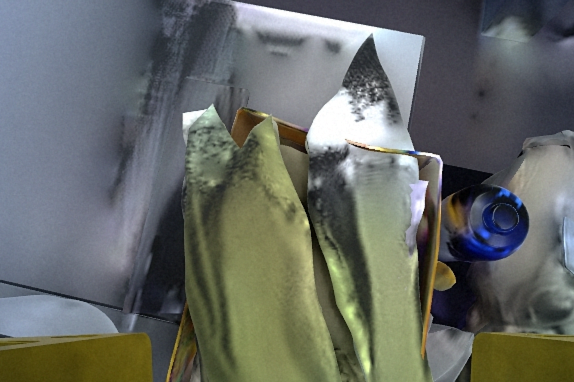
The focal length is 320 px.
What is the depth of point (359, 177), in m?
0.17
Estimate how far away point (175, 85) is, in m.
0.23
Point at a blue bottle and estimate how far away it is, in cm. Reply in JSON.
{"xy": [496, 236], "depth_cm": 27.5}
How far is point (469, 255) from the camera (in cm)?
29.3
